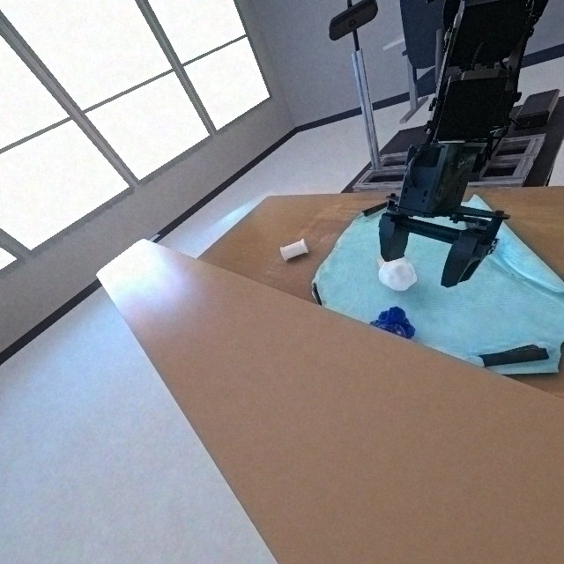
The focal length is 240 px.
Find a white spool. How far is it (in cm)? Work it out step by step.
Position in the image: (299, 249)
Endpoints: (282, 254), (306, 245)
Span in pixels = sqrt((306 - 282)^2 + (254 - 245)^2) = 26 px
Physical span ≈ 5.1 cm
Distance from the camera = focal length * physical span / span in pixels = 240 * 5.1 / 26 = 47.1 cm
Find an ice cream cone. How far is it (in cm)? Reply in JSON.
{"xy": [389, 277], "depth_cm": 30.6}
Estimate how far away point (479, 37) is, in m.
0.149
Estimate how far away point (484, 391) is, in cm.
11.8
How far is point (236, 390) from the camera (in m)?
0.176
